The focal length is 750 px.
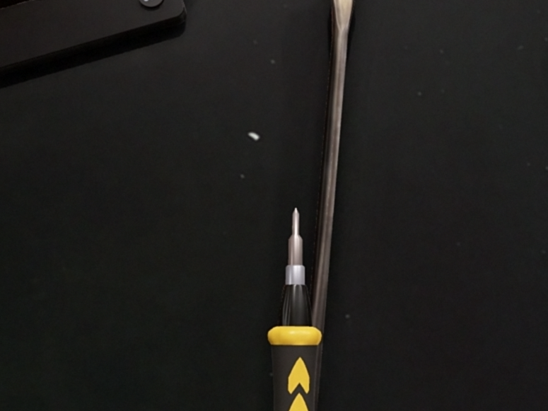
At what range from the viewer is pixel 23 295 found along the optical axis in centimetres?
26.9

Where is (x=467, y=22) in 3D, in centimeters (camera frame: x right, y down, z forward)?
(7.4, -7.0, 28.2)

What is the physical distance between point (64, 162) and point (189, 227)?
0.172ft

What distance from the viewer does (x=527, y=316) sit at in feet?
0.86

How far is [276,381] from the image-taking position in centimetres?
20.1

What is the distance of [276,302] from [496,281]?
0.08 m

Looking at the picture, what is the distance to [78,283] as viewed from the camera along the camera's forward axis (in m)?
0.27

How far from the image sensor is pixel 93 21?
0.922ft

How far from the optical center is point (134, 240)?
0.27m

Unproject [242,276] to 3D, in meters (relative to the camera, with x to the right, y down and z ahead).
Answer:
(-0.011, 0.026, 0.267)

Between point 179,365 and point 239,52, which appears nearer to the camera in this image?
point 179,365

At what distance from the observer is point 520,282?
0.864 feet

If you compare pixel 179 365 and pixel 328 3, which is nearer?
pixel 179 365

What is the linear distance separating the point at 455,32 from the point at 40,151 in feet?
0.53

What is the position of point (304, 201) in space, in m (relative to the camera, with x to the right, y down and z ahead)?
(0.011, -0.001, 0.272)

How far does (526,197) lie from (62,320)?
0.567 feet

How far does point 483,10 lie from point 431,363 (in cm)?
13.5

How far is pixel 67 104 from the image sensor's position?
28.2cm

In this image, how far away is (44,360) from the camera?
0.868 ft

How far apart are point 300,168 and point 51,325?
105 millimetres
